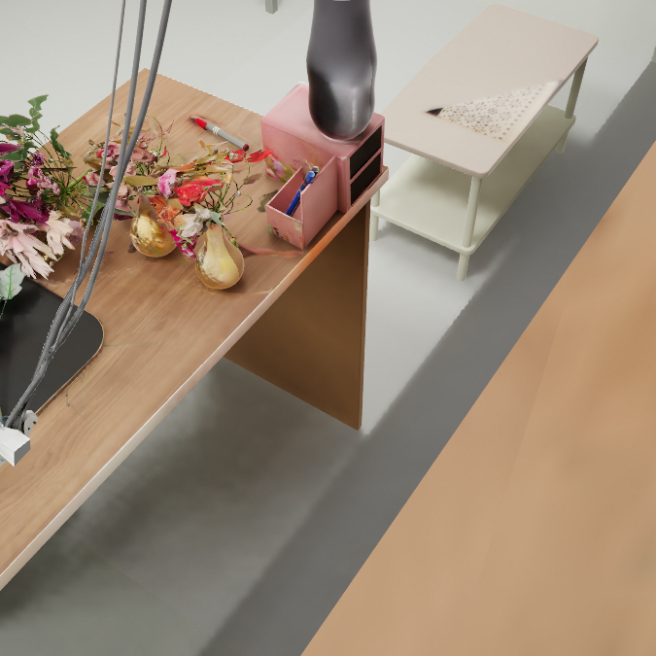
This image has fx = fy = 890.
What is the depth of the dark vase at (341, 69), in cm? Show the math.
Real size: about 9.4 cm
Edge pixels: (307, 69), (376, 69)
Apparent size = 376 - 307 = 69 px
Distance = focal length * real size / apparent size = 890 * 9.4 / 69 = 121.2 cm
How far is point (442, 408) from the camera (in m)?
2.013
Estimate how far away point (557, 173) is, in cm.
246.7
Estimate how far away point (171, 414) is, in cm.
202.3
